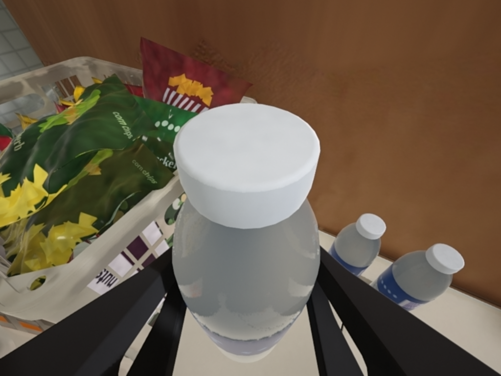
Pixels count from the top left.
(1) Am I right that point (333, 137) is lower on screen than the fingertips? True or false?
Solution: False.
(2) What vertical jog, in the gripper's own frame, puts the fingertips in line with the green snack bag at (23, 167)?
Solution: Move the gripper 0.011 meters up.
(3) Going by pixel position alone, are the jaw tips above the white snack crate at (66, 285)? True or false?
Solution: True.
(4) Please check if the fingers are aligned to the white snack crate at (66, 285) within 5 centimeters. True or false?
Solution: False.
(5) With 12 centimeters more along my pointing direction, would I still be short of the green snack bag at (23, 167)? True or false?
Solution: False.
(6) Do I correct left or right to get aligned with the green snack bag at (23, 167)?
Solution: Should be left.
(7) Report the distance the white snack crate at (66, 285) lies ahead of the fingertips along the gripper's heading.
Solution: About 0.008 meters along the axis.
